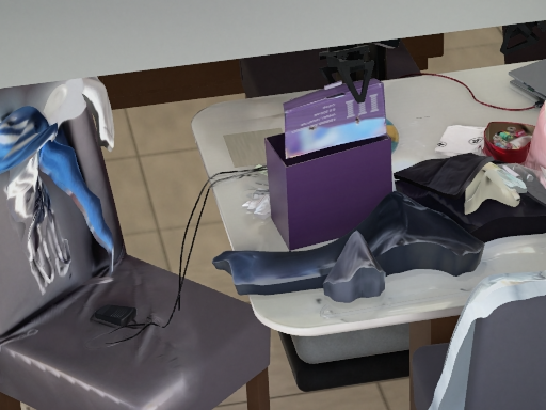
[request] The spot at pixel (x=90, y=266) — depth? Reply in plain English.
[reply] Roughly 4.23 m from the viewpoint.
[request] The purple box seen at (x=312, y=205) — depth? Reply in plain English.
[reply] Roughly 3.67 m from the viewpoint.
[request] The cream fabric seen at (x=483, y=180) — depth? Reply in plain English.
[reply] Roughly 3.69 m from the viewpoint.
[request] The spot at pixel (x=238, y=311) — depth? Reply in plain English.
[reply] Roughly 4.09 m from the viewpoint.
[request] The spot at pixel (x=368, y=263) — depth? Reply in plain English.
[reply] Roughly 3.52 m from the viewpoint.
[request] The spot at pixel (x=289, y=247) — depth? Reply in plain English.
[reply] Roughly 3.69 m from the viewpoint.
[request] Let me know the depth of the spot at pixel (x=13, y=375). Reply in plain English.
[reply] Roughly 4.05 m from the viewpoint.
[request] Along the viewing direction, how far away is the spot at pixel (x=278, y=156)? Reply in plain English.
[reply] Depth: 3.64 m.
